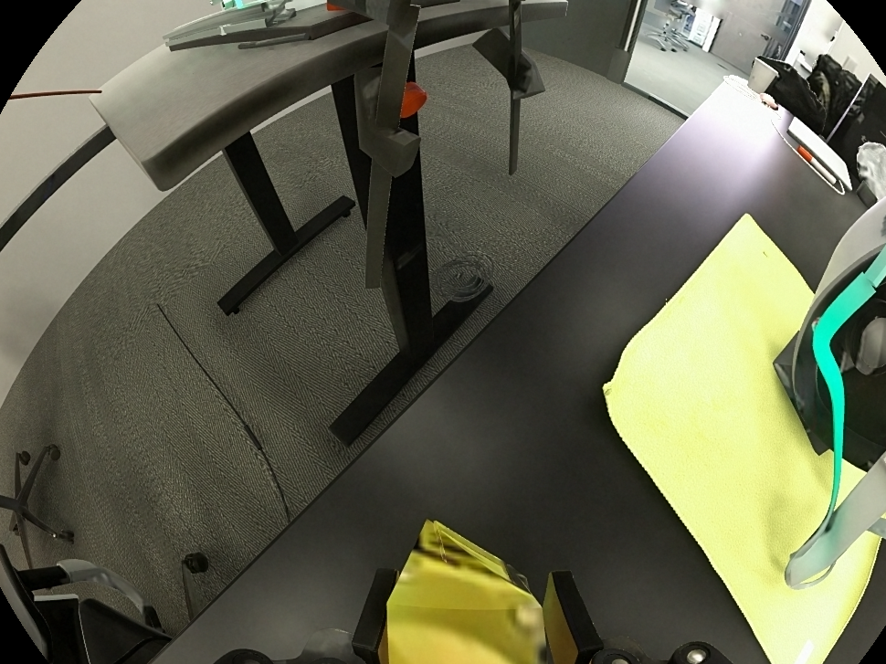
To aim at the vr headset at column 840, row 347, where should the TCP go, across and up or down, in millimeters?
258 mm to the right and 77 mm up should do it.
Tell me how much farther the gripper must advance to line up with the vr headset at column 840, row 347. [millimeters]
44 mm in the pointing direction.
